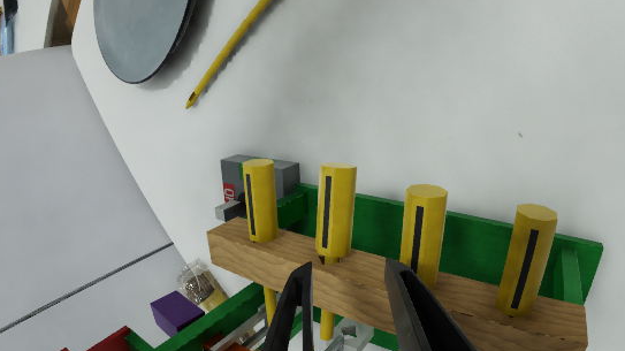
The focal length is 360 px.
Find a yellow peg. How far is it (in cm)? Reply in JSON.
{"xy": [341, 210], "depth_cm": 16.0}
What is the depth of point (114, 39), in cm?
35.4
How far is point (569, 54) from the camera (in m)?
0.149
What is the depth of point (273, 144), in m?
0.283
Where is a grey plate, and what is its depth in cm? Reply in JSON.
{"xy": [143, 4], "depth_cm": 31.2}
